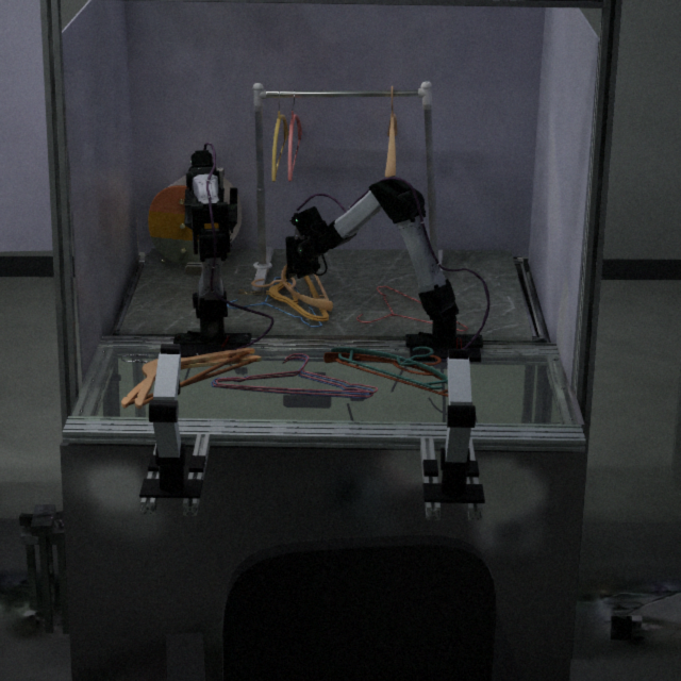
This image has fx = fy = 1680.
Question: Check whether pixel column 557, row 595 lies at a greater depth than pixel column 505, row 288. True or false?
Answer: False

Question: distance from the clothes rack at column 259, row 94 to pixel column 507, row 339 in metres?
Answer: The distance is about 1.00 m.

Question: pixel column 433, row 388 vs pixel column 629, row 563, which is further away
Answer: It would be pixel column 629, row 563.

Question: What's the distance from my viewpoint to pixel column 507, row 339 in metres?
Answer: It's 4.47 m away.

Question: I'm trying to tell which is farther from the camera, the clothes rack at column 259, row 94 or pixel column 259, row 480.
Answer: The clothes rack at column 259, row 94 sits farther back.

Question: How far is it from pixel column 433, row 388 over to pixel column 259, row 480 in metres?
Answer: approx 0.49 m

Question: From where this photo was taken, how far away is pixel column 598, row 526 in metres?
Answer: It's about 5.08 m away.

